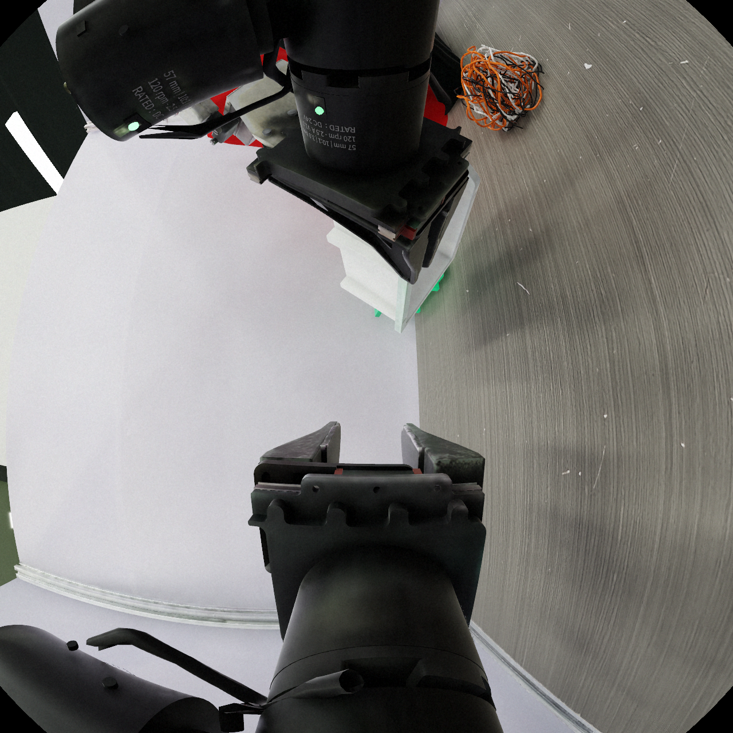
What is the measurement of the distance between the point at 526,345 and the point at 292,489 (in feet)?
0.93

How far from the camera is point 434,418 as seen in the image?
0.54m

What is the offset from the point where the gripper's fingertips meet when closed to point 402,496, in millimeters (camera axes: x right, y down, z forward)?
(9, -5, -96)

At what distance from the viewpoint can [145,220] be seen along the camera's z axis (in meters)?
0.59

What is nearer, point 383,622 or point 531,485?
point 383,622

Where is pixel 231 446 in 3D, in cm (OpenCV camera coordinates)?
(-24.4, 14.5, 55.8)

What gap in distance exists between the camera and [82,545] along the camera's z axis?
44.3 cm

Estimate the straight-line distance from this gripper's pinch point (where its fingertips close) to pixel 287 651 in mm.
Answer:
143

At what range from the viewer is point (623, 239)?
0.603 ft

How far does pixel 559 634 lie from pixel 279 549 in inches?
11.97

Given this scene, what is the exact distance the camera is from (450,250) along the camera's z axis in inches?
14.11

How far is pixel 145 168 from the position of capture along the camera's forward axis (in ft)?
2.00

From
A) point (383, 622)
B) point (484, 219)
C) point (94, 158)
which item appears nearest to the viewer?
point (383, 622)

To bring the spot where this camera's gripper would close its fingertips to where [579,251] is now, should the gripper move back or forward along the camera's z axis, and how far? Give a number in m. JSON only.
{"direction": "forward", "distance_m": 0.032}

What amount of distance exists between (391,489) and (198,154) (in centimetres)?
89.1

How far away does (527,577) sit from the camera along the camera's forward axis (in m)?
0.27

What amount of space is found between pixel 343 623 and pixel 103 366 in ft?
2.29

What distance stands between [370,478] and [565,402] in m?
0.23

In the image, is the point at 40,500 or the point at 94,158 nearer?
the point at 40,500

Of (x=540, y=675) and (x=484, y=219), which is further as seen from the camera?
(x=484, y=219)

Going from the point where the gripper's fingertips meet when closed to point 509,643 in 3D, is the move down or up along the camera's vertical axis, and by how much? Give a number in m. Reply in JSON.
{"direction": "down", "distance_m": 0.276}

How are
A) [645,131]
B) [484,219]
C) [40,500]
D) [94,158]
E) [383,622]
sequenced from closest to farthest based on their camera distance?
[383,622] → [645,131] → [484,219] → [40,500] → [94,158]

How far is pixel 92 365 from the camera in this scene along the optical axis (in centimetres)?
51.8

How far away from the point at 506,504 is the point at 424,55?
38.7cm

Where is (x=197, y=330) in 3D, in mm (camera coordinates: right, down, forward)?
(-322, -69, 581)

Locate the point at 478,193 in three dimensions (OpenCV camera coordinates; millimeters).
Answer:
(148, -228, 386)

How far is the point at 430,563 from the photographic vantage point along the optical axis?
0.09 meters
